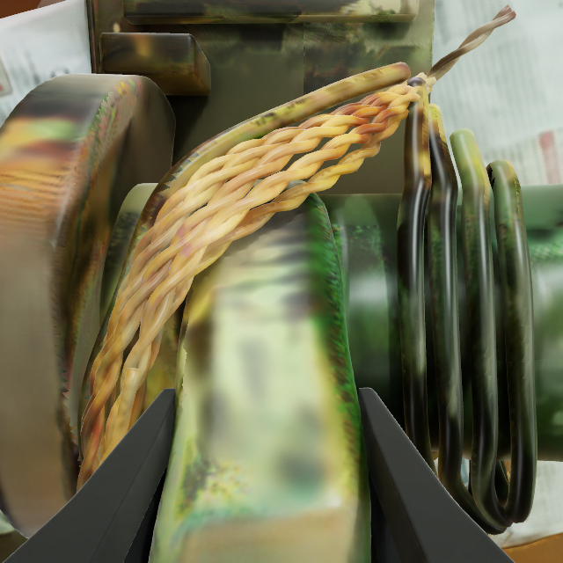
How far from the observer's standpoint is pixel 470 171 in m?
0.14

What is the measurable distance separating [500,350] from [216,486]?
0.09 m

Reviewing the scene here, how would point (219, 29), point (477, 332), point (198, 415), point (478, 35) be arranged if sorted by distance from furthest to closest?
point (219, 29), point (478, 35), point (477, 332), point (198, 415)

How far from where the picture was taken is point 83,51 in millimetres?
241

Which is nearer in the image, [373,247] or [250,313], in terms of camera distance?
[250,313]

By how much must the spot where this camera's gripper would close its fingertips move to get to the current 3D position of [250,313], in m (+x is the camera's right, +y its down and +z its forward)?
(-0.004, -0.020, 0.000)

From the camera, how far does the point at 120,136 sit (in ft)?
0.53

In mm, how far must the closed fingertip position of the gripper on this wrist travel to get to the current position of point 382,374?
45

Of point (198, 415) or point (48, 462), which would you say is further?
point (48, 462)

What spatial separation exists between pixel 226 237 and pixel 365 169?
0.16 m

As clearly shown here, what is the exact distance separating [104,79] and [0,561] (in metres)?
0.27

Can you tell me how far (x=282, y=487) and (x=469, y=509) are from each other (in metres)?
0.11

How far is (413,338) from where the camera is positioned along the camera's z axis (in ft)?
0.41

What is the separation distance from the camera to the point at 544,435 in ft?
0.46

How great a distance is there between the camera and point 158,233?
11.1 centimetres

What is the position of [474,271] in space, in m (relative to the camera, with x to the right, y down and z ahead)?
(0.053, -0.003, 0.127)

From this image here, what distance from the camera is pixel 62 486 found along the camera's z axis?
13.5 centimetres

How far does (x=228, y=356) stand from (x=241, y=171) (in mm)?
51

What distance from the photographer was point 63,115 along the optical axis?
0.14m

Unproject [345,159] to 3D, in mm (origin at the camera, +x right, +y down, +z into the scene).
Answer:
(18, -35, 133)

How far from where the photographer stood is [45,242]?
122 mm

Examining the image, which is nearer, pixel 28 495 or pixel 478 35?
pixel 28 495

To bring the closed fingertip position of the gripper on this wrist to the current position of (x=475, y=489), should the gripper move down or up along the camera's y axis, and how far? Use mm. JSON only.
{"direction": "down", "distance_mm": 37}

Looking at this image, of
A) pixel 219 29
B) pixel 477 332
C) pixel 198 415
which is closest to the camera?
pixel 198 415

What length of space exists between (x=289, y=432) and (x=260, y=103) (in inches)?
7.94

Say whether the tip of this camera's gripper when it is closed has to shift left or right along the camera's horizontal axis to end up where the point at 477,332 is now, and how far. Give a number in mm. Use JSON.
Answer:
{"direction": "right", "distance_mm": 55}

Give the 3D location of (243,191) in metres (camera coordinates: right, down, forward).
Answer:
(-0.009, -0.021, 0.110)
